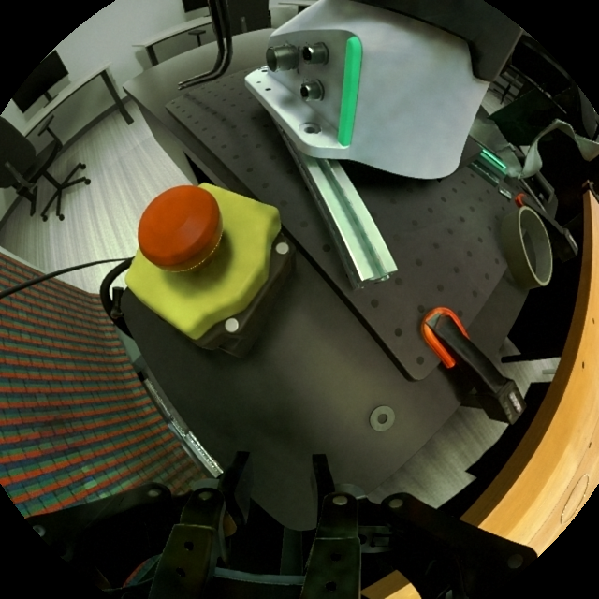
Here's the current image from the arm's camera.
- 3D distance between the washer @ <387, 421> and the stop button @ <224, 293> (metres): 0.134
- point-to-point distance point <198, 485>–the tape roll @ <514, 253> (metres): 0.276
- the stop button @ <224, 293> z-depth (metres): 0.107
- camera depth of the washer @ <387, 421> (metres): 0.144
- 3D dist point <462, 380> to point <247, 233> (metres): 0.186
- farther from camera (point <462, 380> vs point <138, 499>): point <462, 380>
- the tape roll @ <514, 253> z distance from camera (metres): 0.156
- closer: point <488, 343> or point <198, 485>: point <198, 485>
